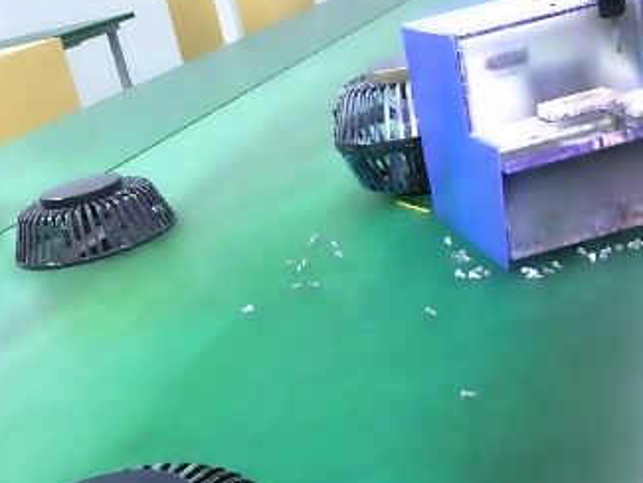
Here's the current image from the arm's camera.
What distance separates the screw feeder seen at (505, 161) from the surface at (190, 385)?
21.6 cm
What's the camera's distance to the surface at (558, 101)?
59.9 cm
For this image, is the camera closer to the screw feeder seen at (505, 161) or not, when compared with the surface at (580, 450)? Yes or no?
no
